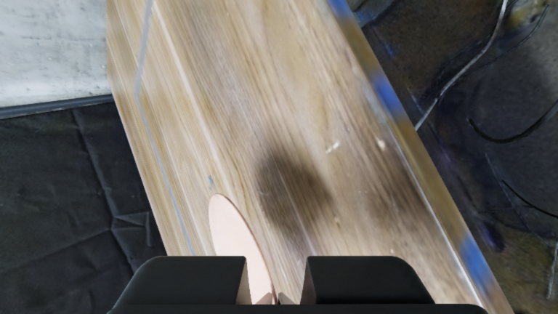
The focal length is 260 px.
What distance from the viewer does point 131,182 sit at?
2.491ft

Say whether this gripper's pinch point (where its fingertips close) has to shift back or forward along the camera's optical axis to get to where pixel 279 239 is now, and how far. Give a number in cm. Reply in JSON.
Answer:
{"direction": "forward", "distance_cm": 10.8}

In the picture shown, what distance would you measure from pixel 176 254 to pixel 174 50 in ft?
1.570

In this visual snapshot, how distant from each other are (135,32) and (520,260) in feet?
3.964

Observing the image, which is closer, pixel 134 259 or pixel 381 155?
pixel 381 155

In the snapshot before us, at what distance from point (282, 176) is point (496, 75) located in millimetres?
871

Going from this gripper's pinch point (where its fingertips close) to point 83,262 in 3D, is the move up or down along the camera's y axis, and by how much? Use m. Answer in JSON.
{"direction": "down", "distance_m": 0.174}

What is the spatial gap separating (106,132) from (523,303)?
1418 millimetres

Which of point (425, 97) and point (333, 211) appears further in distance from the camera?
point (425, 97)

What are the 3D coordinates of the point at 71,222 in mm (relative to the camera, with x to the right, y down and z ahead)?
(-518, 162, 655)

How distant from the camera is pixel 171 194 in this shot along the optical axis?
53.0 cm

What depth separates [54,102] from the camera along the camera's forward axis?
74.4 cm

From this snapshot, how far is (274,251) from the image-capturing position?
26.9 cm

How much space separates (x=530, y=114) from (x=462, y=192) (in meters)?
0.308

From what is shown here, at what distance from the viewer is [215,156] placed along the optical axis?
326mm

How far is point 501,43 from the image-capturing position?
0.743 metres

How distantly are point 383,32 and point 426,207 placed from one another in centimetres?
103.3

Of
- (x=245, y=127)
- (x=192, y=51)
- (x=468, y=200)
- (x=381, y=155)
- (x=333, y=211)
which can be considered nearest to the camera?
(x=381, y=155)

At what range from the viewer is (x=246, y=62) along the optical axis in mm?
230

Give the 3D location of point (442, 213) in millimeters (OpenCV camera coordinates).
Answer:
(86, 30, 138)

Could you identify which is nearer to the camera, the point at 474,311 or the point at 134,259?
the point at 474,311

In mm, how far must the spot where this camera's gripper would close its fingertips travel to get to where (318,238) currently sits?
72

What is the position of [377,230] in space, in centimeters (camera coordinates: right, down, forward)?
(6.2, 4.6, 16.5)

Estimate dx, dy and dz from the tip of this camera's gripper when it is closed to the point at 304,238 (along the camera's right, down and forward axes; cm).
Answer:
(2.4, -1.0, 7.7)

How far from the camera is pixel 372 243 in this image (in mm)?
170

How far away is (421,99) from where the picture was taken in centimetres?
93.9

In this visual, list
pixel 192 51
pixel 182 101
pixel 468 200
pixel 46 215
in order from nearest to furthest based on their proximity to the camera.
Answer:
1. pixel 192 51
2. pixel 182 101
3. pixel 46 215
4. pixel 468 200
